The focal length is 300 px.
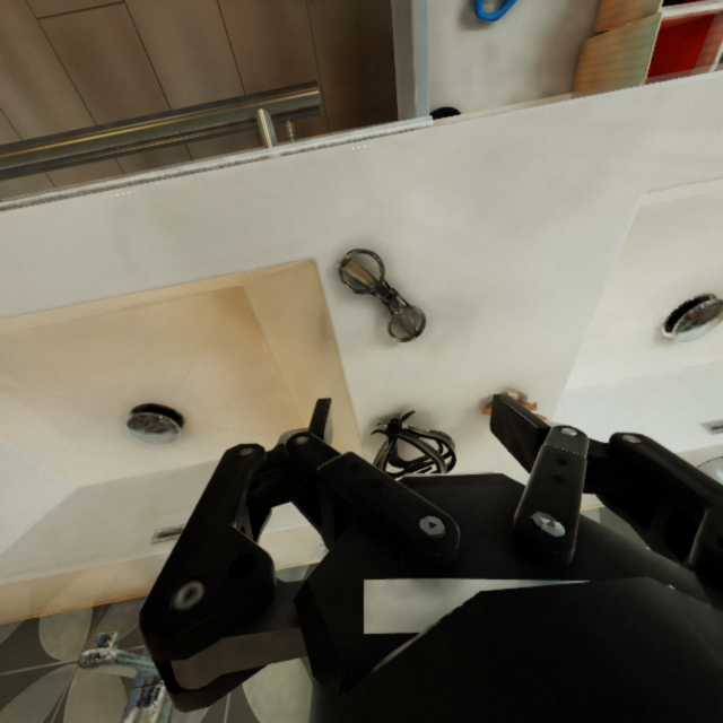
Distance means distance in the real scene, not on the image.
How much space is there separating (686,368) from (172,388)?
2.484 feet

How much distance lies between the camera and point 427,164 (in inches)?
5.90

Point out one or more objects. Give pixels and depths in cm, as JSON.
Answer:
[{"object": "folding scissors", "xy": [393, 301], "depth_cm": 19.0}]

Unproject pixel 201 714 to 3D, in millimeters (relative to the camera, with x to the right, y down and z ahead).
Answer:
(-189, 417, 350)

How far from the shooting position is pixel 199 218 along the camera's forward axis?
0.500 ft

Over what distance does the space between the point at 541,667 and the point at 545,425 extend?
10.9cm

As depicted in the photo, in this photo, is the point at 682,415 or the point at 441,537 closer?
the point at 441,537

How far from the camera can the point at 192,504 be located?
0.422 metres

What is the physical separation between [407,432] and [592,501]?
396mm

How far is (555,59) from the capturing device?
32.8cm

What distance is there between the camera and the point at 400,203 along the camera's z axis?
160 mm

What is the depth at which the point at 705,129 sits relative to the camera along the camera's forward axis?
0.155 metres

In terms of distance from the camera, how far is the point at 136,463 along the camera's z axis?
0.457 metres

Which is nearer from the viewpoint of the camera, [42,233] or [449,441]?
[42,233]

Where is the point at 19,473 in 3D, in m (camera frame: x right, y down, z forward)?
(-0.471, 0.155, 0.409)

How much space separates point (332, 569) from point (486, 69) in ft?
1.552

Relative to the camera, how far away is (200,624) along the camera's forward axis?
55 millimetres

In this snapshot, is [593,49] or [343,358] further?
[593,49]
